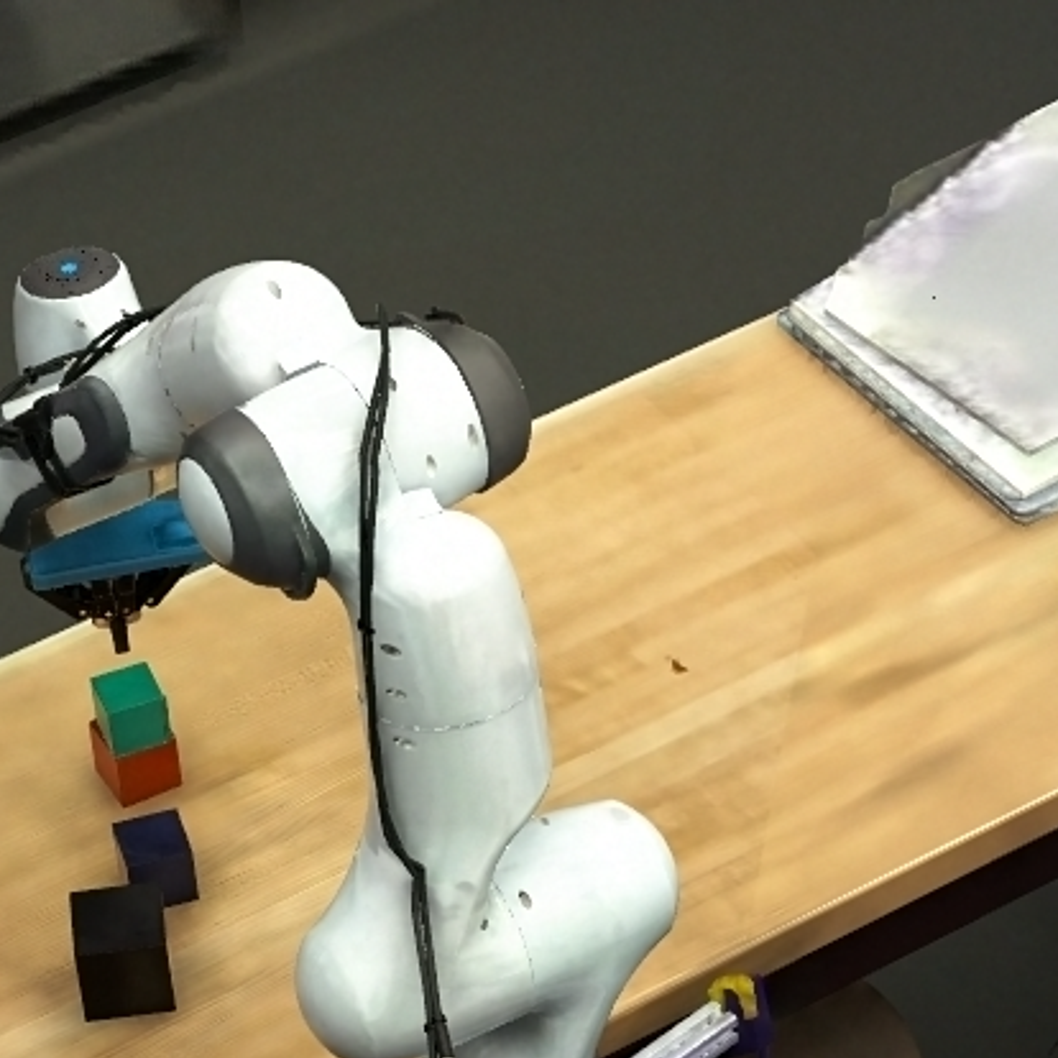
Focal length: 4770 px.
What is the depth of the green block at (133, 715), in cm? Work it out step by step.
True span ≈ 6.1 cm
Opposite edges: (119, 669), (143, 748)
Apparent span = √((143 − 119)² + (748 − 669)²) = 83 px
Distance from the camera = focal length × true span ÷ apparent span = 4770 × 6.1 ÷ 83 = 350.6 cm
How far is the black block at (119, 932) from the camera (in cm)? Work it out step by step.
True span ≈ 9.3 cm
Opposite edges: (114, 887), (130, 1016)
Apparent span = √((130 − 114)² + (1016 − 887)²) = 130 px
Distance from the camera = focal length × true span ÷ apparent span = 4770 × 9.3 ÷ 130 = 341.2 cm
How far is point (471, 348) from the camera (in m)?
2.83
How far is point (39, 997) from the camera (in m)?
3.44
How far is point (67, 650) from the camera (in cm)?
370.9
